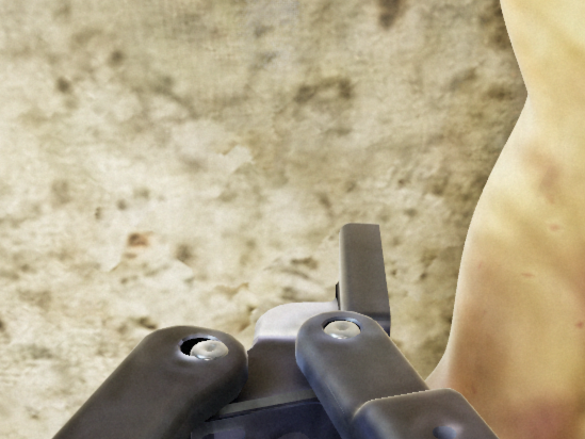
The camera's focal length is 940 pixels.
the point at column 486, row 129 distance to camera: 181 mm.
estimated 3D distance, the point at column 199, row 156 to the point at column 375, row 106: 35 mm.
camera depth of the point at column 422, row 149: 183 mm.
